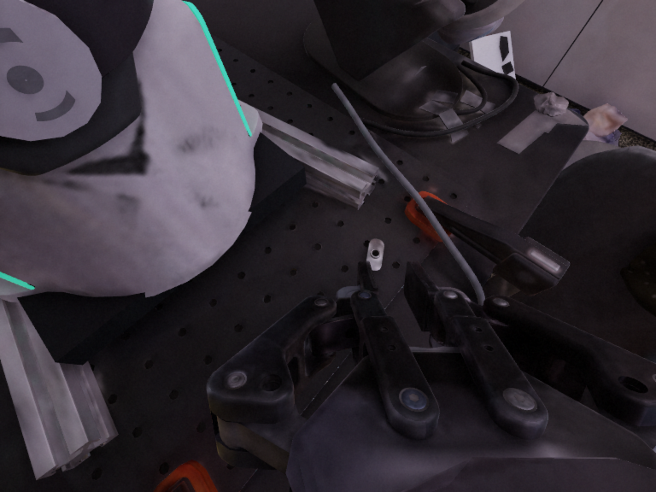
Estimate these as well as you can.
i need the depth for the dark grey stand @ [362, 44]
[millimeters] 261
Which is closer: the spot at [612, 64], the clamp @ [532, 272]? clamp @ [532, 272]
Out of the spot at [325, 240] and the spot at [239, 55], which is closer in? spot at [325, 240]
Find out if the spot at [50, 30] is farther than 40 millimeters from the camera Yes
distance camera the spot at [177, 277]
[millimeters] 164
